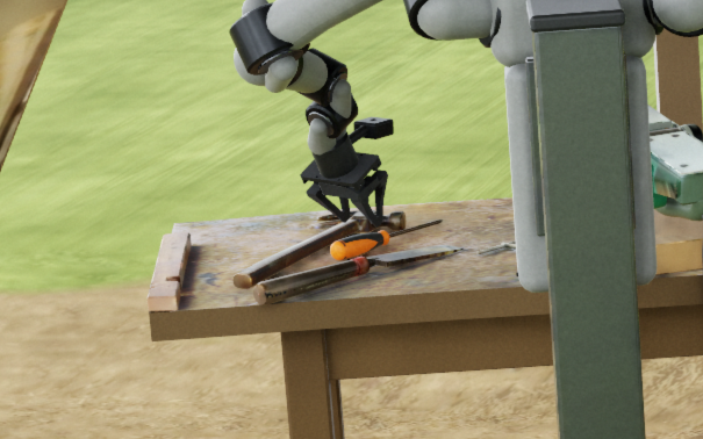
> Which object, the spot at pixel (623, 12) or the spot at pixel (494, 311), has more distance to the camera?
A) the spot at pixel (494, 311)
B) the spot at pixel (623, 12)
A)
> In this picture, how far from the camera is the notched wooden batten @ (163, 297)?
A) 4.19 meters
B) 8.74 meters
A)
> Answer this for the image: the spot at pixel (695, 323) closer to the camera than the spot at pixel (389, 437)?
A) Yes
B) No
A)
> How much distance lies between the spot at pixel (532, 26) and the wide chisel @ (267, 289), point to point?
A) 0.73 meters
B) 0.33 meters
A)
